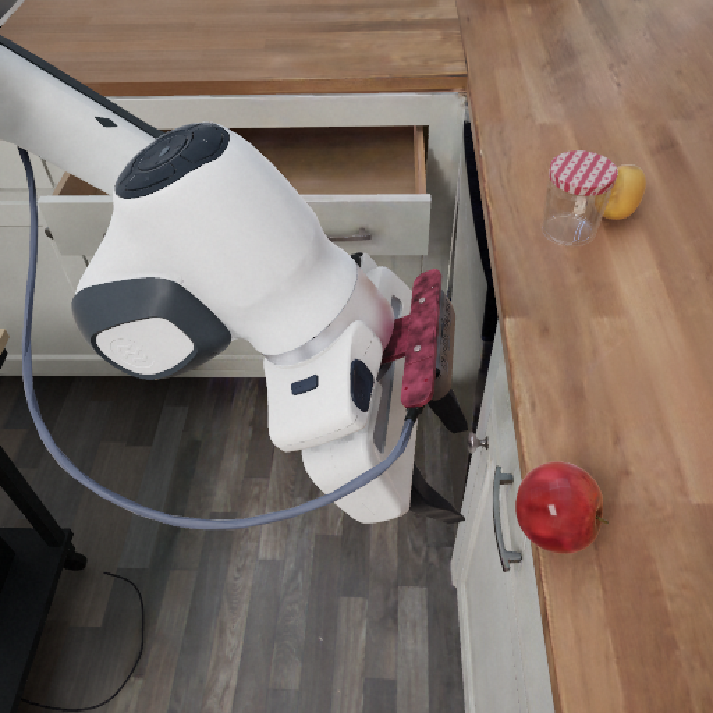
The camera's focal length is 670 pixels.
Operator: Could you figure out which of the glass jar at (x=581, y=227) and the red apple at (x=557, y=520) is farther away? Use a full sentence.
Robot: Of the pair the glass jar at (x=581, y=227) and the red apple at (x=557, y=520), the one farther out is the glass jar.
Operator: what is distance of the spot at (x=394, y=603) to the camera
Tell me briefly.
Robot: The depth of the spot at (x=394, y=603) is 1.507 metres.
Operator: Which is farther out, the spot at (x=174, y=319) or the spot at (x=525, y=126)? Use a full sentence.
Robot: From the camera's viewpoint, the farther of the spot at (x=174, y=319) and the spot at (x=525, y=126) is the spot at (x=525, y=126).
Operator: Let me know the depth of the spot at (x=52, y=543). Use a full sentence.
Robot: The distance from the camera to the spot at (x=52, y=543) is 1.466 metres.
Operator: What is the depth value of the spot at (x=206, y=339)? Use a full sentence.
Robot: The distance between the lens and the spot at (x=206, y=339) is 0.410 metres.
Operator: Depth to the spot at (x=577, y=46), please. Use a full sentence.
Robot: From the lens, the spot at (x=577, y=46) is about 1.290 metres away.
